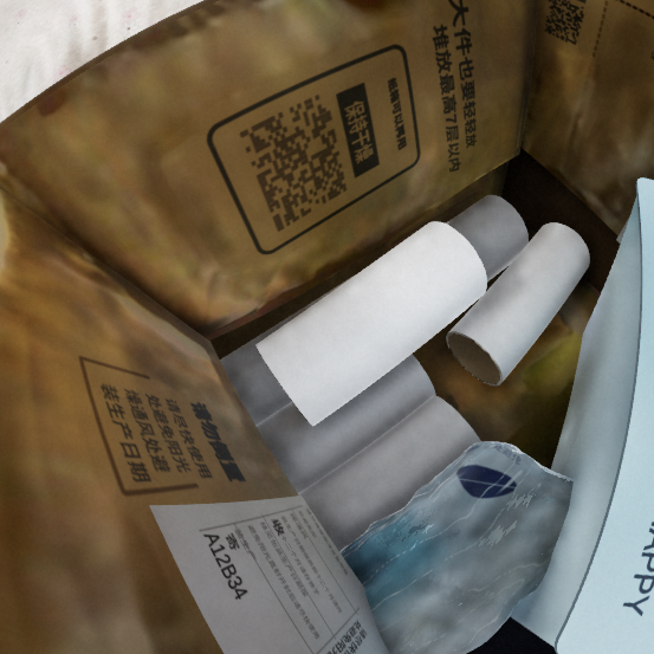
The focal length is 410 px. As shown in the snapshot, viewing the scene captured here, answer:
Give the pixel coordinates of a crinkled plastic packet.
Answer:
(435, 599)

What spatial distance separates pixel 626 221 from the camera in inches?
6.20

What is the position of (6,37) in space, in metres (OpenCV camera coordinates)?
(-0.487, -0.428, 0.362)

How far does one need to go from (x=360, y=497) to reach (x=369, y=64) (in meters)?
0.17

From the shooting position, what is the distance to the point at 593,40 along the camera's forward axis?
0.12 m

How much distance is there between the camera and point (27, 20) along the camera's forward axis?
35.9cm

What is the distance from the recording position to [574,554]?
0.08 metres

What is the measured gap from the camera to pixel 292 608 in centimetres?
8.5

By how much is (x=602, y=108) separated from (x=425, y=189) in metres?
0.10

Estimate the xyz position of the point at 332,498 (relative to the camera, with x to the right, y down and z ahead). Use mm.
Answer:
(3, 73, 163)

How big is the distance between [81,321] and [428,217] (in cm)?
19.3

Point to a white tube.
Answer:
[506, 335]

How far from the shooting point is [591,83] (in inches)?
5.30

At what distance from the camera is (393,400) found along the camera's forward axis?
18.2 centimetres

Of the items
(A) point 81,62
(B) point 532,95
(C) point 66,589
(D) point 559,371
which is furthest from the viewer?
(A) point 81,62

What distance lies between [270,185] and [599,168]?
158 millimetres

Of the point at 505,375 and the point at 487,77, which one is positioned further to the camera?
the point at 505,375

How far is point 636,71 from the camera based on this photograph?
4.36 inches

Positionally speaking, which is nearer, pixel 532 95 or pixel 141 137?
pixel 141 137
